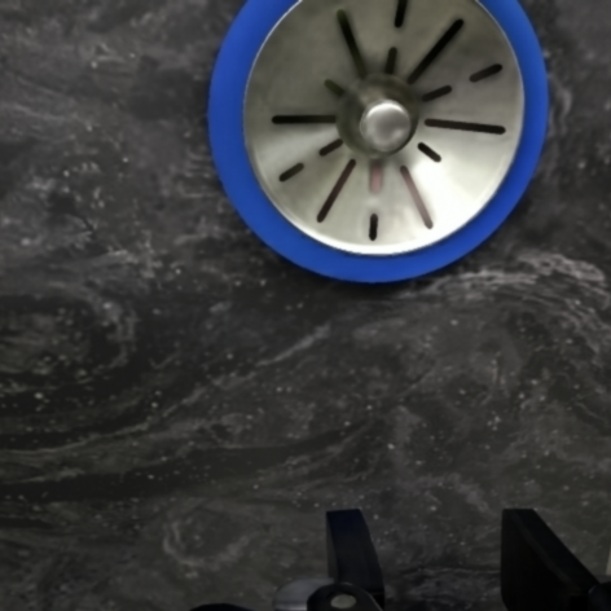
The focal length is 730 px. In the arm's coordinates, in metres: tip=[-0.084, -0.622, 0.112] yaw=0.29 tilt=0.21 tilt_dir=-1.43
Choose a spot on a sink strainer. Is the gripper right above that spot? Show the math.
Sink strainer: pixel (378, 109)
Where the gripper would land: (374, 347)
Offset right in the image ≈ -0.004 m
Offset up in the image ≈ 0.090 m
Image right, in the arm's axes = (cos(yaw), sin(yaw)) = (cos(0.29), sin(0.29)) = (0.958, 0.286)
Image up, in the arm's axes = (-sin(yaw), cos(yaw)) = (-0.286, 0.958)
Move = offset right * image right + offset up * image up = -0.004 * (0.958, 0.286) + 0.090 * (-0.286, 0.958) = (-0.030, 0.085) m
Target = tip + move = (-0.084, -0.622) + (-0.030, 0.085) = (-0.114, -0.537) m
Distance to move = sqrt((-0.030)^2 + 0.085^2) = 0.090 m
Lined up (within 0.02 m)? 0.090 >= 0.02, so no
